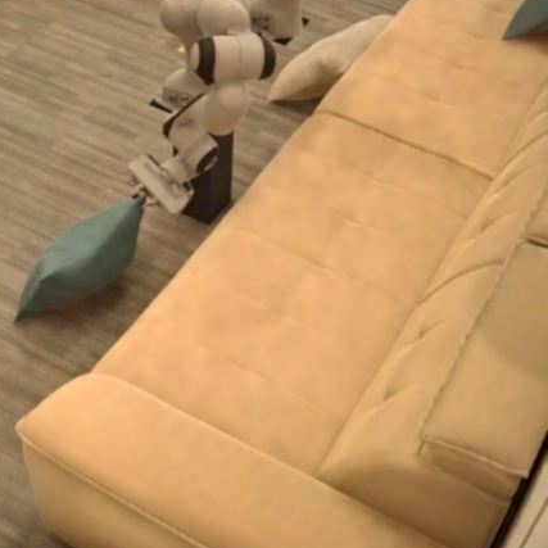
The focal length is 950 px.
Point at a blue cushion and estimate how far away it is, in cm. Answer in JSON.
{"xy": [73, 276], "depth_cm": 257.6}
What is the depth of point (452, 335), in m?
2.013
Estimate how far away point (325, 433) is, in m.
2.167
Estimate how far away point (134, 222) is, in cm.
270.9
